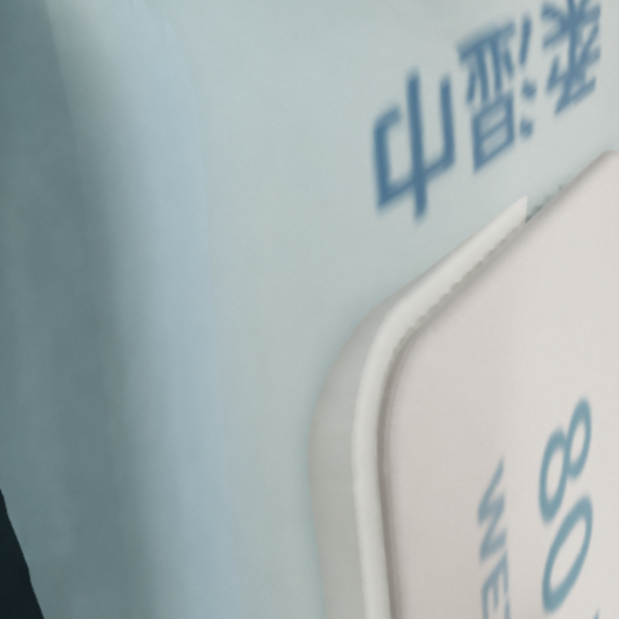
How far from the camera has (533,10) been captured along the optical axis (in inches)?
5.68

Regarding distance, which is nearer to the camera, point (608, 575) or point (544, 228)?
point (544, 228)

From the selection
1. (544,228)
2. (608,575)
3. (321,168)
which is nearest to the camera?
(321,168)

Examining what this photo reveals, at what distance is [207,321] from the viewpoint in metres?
0.111

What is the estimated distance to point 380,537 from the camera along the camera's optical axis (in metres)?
0.122

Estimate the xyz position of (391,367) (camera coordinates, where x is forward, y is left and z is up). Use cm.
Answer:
(12.0, -0.7, -0.5)

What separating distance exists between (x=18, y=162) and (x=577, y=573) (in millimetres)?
84

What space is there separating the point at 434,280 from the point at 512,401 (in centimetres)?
2.0

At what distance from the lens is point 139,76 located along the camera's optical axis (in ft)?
0.347

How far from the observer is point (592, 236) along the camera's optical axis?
0.522ft

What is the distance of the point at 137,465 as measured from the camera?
116 mm

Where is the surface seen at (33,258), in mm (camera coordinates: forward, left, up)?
(118, 22, 4)

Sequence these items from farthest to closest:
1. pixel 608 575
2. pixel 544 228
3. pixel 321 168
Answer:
pixel 608 575
pixel 544 228
pixel 321 168

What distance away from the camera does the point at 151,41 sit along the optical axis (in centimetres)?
10.5

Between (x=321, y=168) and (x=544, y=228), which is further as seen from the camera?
(x=544, y=228)

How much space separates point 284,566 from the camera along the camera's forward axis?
0.392ft

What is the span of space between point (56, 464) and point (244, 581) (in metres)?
0.019

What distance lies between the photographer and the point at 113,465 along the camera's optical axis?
118 millimetres

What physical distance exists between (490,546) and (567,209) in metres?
0.035

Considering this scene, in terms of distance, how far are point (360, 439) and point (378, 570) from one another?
1.3 centimetres

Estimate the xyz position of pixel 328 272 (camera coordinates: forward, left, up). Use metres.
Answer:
(0.116, -0.001, 0.003)
